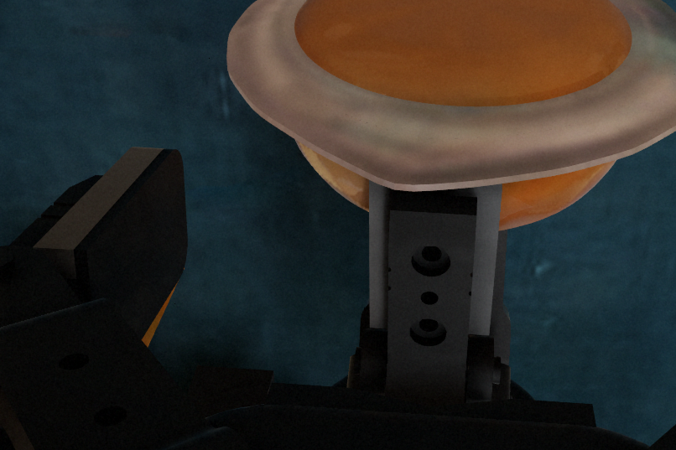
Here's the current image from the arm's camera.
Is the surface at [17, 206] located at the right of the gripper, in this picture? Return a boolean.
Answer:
False
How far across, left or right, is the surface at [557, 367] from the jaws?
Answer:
Right: 5.1 centimetres.
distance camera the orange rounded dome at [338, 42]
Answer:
16.4 centimetres.
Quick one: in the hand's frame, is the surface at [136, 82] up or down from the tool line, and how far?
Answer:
Down: 6.2 centimetres.
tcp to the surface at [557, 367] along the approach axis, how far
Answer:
29.8 centimetres.
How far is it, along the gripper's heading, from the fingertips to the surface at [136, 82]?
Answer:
26.1 centimetres.
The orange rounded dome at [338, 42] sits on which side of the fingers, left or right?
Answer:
Left.
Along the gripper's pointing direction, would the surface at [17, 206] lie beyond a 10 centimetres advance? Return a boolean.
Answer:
True
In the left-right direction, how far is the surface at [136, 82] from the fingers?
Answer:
Left: 15.3 centimetres.
